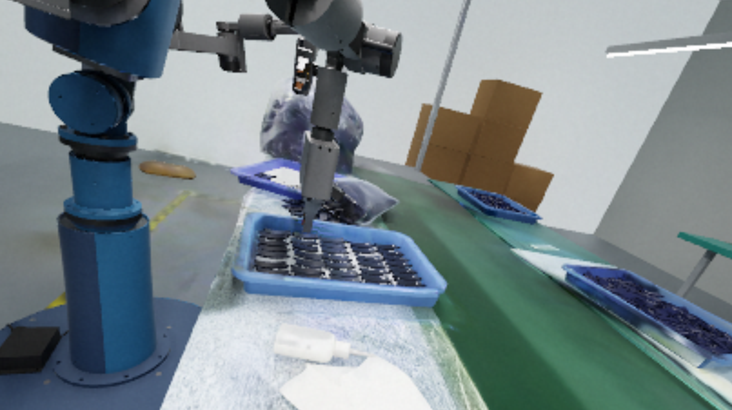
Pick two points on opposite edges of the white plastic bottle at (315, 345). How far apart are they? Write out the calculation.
Real size ≈ 12.3 cm
Edge pixels: (276, 338), (375, 356)
Apparent size = √((375 - 276)² + (356 - 338)²) = 101 px
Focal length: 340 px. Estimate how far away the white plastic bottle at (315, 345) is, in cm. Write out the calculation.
Distance from the camera = focal length · real size / apparent size = 340 · 12.3 / 101 = 41.4 cm
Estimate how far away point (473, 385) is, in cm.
43.7
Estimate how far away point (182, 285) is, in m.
1.684
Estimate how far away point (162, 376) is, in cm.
86.3
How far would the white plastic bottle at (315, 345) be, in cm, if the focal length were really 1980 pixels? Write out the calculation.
Distance from the camera = focal length · real size / apparent size = 1980 · 12.3 / 101 = 241.1 cm
